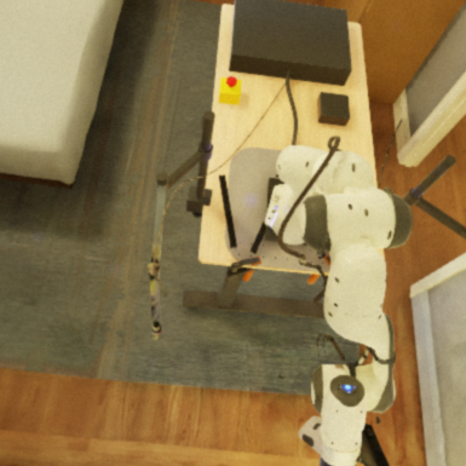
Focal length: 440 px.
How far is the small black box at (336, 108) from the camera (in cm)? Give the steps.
True span ~ 12.6 cm
Edge pixels: (317, 108), (349, 108)
Apparent span = 349 - 317 = 32 px
Distance = focal length * true span / apparent span = 440 * 12.6 / 32 = 173.2 cm
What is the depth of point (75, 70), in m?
1.944
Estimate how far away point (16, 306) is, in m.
2.020
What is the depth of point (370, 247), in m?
0.821
